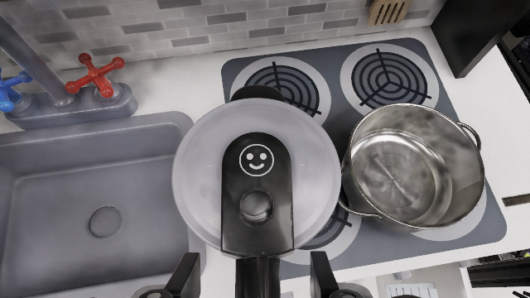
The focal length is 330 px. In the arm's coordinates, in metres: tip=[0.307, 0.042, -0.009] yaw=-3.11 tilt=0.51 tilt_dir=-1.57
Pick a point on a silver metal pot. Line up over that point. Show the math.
Silver metal pot: at (402, 184)
Going straight down, the gripper lands at: (256, 274)
Offset right in the image ≈ 0.149 m
Offset up in the image ≈ 0.093 m
Image right, in the arm's axes = (cos(yaw), sin(yaw)) = (cos(-3.11), sin(-3.11)) = (-1.000, -0.032)
Image up, in the arm's axes = (-sin(yaw), cos(yaw)) = (0.032, -1.000)
Move = offset right * image right + offset up * image up = 0.149 * (-1.000, -0.032) + 0.093 * (0.032, -1.000) = (-0.146, -0.098) m
New position = tip + move = (0.307, 0.042) + (-0.146, -0.098) = (0.161, -0.056) m
Distance to move = sqrt((-0.146)^2 + (-0.098)^2) = 0.176 m
Lined up before moving (within 0.02 m)? 0.176 >= 0.02, so no
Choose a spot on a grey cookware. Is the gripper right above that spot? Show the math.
Grey cookware: at (270, 156)
Going straight down, the gripper lands at: (256, 274)
Offset right in the image ≈ 0.010 m
Offset up in the image ≈ 0.080 m
Image right, in the arm's axes = (cos(yaw), sin(yaw)) = (cos(-3.11), sin(-3.11)) = (-1.000, -0.032)
Image up, in the arm's axes = (-sin(yaw), cos(yaw)) = (0.032, -1.000)
Move = offset right * image right + offset up * image up = 0.010 * (-1.000, -0.032) + 0.080 * (0.032, -1.000) = (-0.007, -0.080) m
New position = tip + move = (0.307, 0.042) + (-0.007, -0.080) = (0.300, -0.038) m
Distance to move = sqrt((-0.007)^2 + (-0.080)^2) = 0.080 m
Lined up (within 0.02 m)? 0.080 >= 0.02, so no
